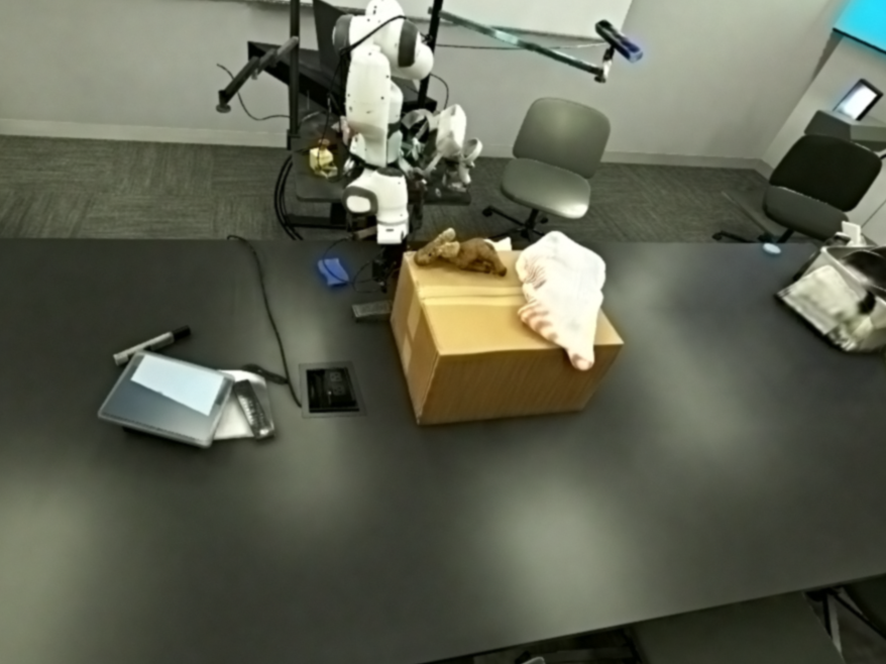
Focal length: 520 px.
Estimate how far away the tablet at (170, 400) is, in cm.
114.9
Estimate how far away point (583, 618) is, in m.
1.018
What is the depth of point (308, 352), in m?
1.392
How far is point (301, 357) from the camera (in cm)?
137.6
